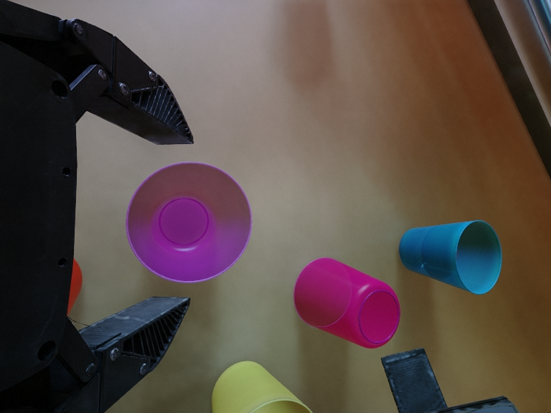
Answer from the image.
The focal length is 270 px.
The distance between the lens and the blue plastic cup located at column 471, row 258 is 0.323 m.
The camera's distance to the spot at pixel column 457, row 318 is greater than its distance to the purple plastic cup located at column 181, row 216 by 0.142 m.
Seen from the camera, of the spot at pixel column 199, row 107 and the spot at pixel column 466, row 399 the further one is the spot at pixel column 466, row 399.
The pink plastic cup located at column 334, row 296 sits 0.239 m from the camera.
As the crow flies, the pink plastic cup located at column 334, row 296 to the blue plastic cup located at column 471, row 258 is 0.203 m.
